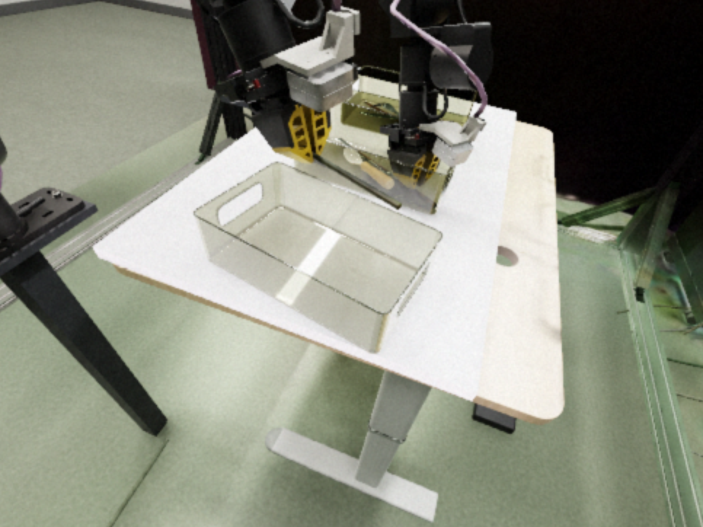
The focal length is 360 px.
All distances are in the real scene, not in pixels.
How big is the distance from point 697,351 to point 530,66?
126.6cm

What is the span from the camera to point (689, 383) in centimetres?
110.5

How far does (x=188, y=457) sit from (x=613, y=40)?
2018 mm

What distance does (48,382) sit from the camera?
3.191ft

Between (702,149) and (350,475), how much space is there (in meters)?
1.542

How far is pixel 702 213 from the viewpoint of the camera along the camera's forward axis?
54.49 inches

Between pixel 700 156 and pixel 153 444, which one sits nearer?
pixel 153 444

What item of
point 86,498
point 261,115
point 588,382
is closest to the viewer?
point 261,115

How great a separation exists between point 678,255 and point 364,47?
175.1 centimetres

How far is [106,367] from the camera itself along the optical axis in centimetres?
67.3

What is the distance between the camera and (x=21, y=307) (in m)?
1.135

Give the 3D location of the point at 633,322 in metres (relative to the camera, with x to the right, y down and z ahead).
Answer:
(1.014, 0.213, 1.255)

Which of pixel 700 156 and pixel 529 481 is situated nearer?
pixel 529 481

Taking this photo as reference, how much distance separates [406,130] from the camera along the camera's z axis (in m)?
0.520

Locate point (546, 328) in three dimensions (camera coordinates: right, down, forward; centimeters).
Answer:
(25.8, 8.6, 46.4)

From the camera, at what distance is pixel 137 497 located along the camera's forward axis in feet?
2.617

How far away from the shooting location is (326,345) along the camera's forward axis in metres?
0.433
